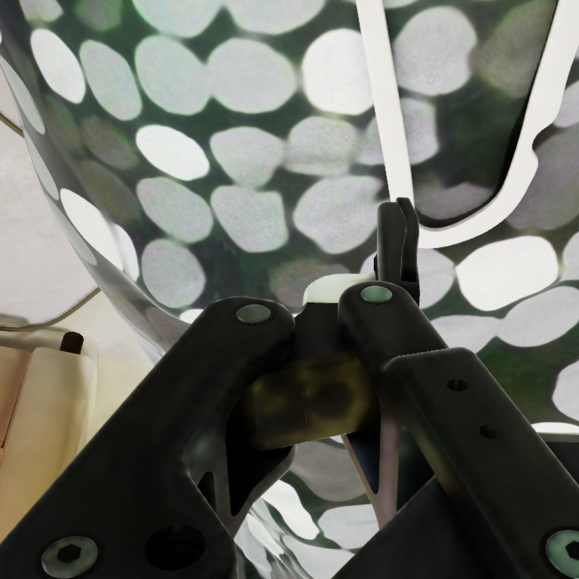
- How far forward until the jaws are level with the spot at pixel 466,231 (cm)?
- 21.9 cm ahead.
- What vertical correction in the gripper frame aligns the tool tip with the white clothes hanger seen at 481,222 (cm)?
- The gripper should go 9.2 cm down.
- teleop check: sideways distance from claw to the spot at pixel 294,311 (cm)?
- About 7.6 cm to the left.
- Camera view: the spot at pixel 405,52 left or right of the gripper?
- It's left for the spot at pixel 405,52.
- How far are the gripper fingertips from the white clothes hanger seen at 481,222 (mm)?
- My estimate: 237 mm.
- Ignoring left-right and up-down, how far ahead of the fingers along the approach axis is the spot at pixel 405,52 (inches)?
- 7.8 in from the fingertips.
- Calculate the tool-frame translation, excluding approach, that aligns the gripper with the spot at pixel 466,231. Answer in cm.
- Shift 1.7 cm to the right and 9.8 cm down.
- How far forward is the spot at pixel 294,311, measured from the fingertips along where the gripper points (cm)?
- 26.1 cm ahead.
